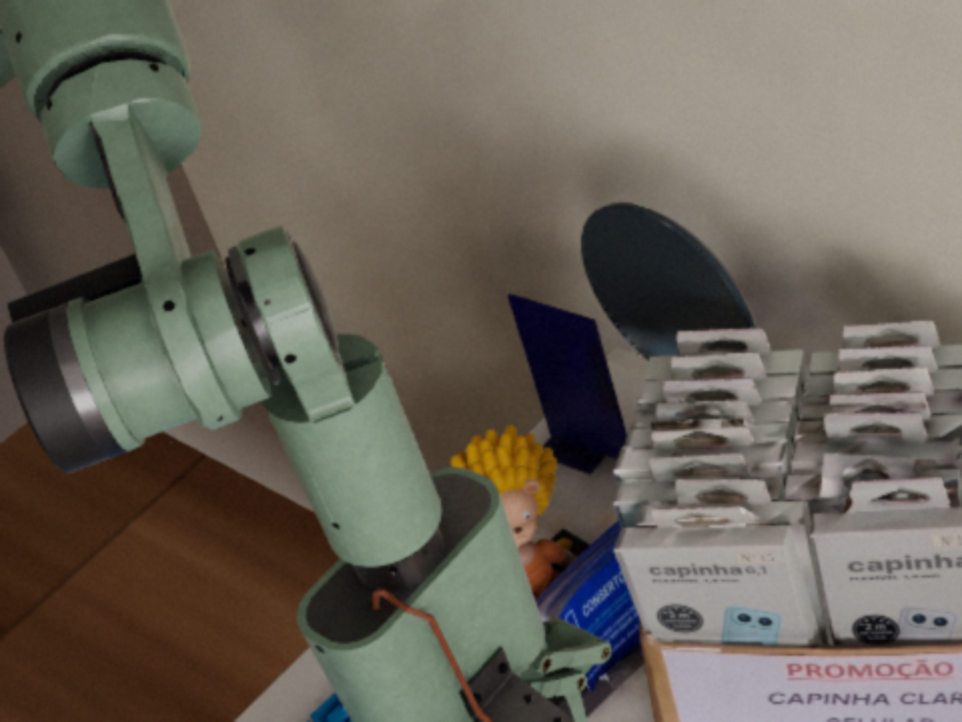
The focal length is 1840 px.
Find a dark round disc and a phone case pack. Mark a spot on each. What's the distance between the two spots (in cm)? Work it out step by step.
Dark round disc: at (656, 299), depth ~ 106.5 cm
Phone case pack: at (684, 602), depth ~ 93.0 cm
Offset in the image plane ~ 15.8 cm
Depth offset = 106.5 - 93.0 = 13.5 cm
Straight-line distance = sqrt(offset in the image plane**2 + depth offset**2) = sqrt(15.8**2 + 13.5**2) = 20.8 cm
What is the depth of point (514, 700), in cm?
78.4
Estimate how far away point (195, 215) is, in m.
2.34
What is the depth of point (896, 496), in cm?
89.5
